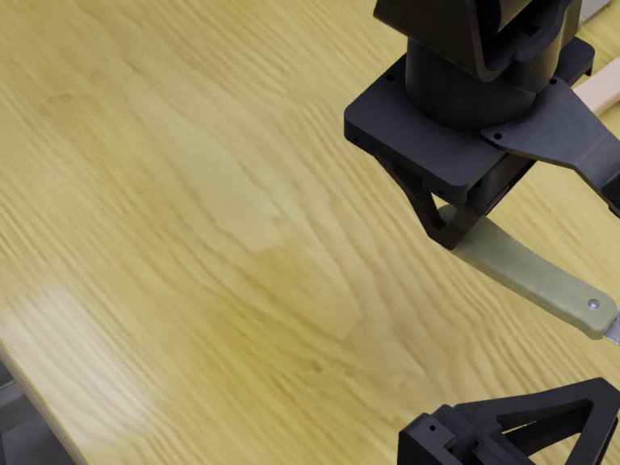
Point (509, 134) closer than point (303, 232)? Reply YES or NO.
YES

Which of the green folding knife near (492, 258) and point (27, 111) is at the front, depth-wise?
green folding knife near (492, 258)

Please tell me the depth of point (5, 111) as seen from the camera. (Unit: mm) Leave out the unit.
1080

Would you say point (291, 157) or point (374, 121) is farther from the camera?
point (291, 157)

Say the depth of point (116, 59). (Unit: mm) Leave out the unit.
1105

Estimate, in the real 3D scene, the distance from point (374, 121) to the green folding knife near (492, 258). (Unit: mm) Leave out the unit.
113

